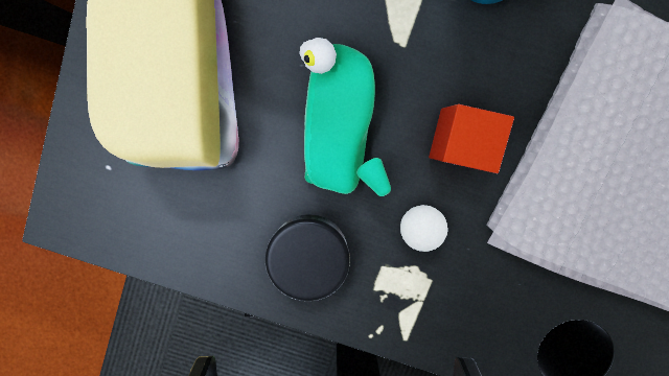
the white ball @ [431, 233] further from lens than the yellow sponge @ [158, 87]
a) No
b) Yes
b
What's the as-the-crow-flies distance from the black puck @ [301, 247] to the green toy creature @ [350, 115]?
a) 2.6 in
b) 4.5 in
b
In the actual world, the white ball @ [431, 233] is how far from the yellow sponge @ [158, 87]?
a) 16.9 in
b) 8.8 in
b
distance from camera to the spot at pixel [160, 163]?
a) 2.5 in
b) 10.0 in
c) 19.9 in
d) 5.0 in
b
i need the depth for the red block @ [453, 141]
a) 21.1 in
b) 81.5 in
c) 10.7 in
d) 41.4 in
c
